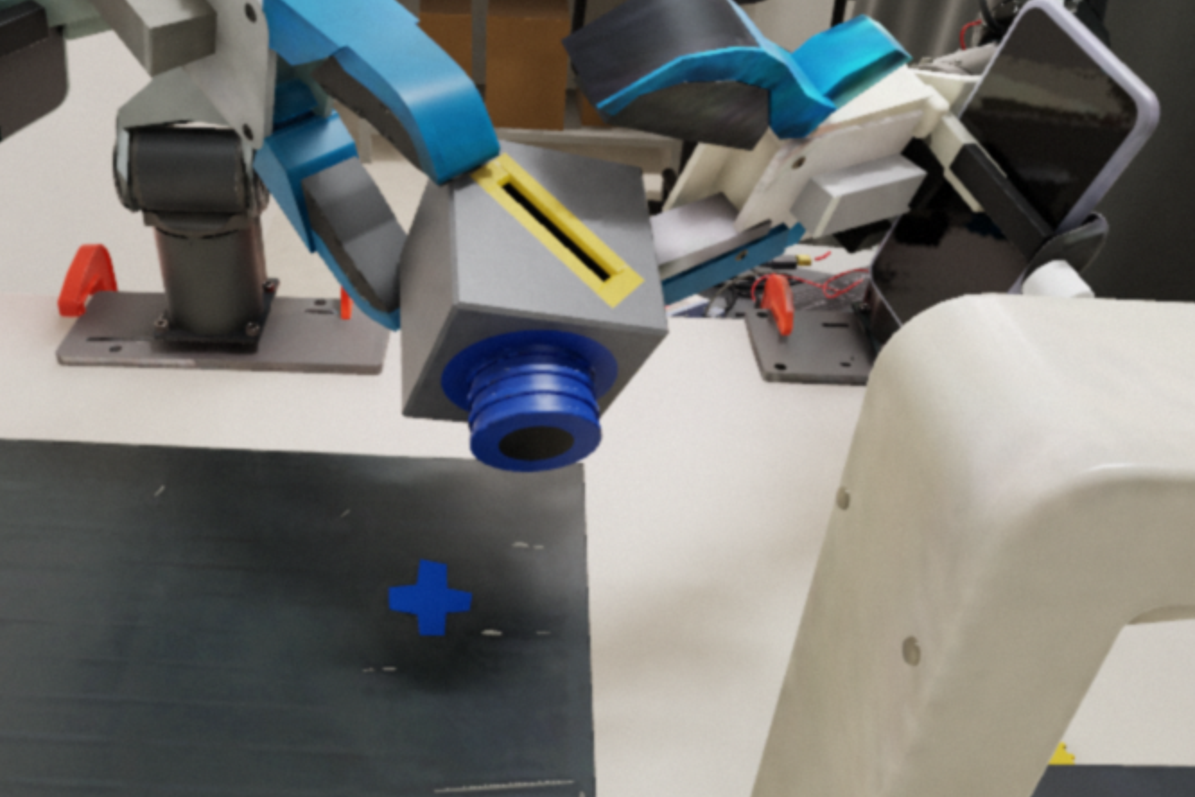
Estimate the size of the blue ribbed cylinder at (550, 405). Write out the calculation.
Real span ~ 4.0 cm
Endpoints: (468, 416), (597, 400)
Apparent span = sqrt((597 - 468)**2 + (416 - 400)**2) = 130 px
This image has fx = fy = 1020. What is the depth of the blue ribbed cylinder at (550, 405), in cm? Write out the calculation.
Depth = focal length * real span / apparent span = 1020 * 4.0 / 130 = 31.4 cm
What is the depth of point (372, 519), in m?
0.423
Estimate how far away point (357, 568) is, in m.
0.400
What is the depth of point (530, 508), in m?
0.434
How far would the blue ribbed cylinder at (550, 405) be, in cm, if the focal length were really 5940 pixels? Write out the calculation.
Depth = focal length * real span / apparent span = 5940 * 4.0 / 130 = 182.8 cm
